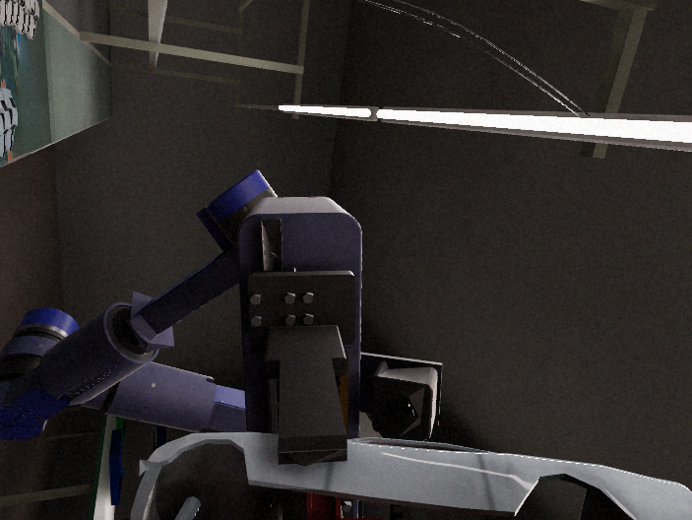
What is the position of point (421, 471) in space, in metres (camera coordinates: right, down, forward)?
(0.017, 0.048, 0.105)

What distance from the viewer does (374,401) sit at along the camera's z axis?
180 millimetres

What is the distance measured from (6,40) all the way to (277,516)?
1.317 meters

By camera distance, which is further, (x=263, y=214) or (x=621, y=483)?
(x=263, y=214)

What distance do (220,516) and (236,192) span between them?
261 millimetres

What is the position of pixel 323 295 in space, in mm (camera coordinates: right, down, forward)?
(-8, 13, 163)

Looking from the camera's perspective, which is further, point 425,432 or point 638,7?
point 638,7

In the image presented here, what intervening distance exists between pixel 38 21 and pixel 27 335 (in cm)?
126.9

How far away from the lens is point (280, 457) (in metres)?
0.104

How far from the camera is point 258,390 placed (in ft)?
0.596

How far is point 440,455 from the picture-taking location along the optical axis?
111 millimetres

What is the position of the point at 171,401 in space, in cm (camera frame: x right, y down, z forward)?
(-21.6, 17.6, 55.5)

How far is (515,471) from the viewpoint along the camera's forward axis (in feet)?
0.347

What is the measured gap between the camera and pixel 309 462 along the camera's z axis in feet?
0.336

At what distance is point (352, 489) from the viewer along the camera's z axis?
100 mm

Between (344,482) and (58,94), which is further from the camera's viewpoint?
(58,94)

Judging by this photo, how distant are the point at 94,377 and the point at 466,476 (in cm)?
40.3

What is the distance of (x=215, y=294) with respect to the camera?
0.387 meters

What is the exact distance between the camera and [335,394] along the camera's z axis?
121mm

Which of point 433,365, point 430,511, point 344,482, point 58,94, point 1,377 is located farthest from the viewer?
point 58,94

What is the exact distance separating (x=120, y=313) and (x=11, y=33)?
41.29 inches

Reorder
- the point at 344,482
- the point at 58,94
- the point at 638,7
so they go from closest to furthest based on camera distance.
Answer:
the point at 344,482 < the point at 638,7 < the point at 58,94

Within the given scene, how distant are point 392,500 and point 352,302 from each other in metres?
0.076
